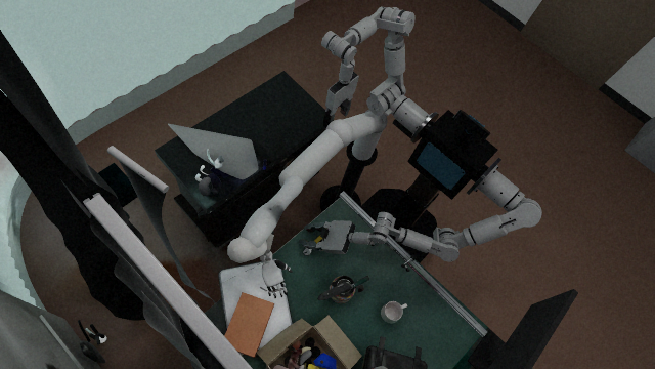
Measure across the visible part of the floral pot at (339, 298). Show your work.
Real size ≈ 15.1 cm
Edge pixels: (334, 301), (364, 288)
Apparent size = √((364 - 334)² + (301 - 288)²) = 33 px
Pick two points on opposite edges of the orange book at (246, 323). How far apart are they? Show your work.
Real size ≈ 15.9 cm
Edge pixels: (231, 318), (264, 331)
Apparent size = √((264 - 231)² + (331 - 318)²) = 35 px
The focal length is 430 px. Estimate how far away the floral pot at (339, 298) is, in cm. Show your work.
Depth = focal length × real size / apparent size = 430 × 15.1 / 33 = 196.8 cm
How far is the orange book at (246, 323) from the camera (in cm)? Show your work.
Depth = focal length × real size / apparent size = 430 × 15.9 / 35 = 195.3 cm
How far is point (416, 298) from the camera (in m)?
2.138
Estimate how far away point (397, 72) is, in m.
1.979
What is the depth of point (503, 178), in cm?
189.0
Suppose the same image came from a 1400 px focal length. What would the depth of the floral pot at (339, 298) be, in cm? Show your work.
Depth = focal length × real size / apparent size = 1400 × 15.1 / 33 = 640.6 cm
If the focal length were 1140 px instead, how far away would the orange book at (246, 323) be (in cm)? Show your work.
Depth = focal length × real size / apparent size = 1140 × 15.9 / 35 = 517.9 cm
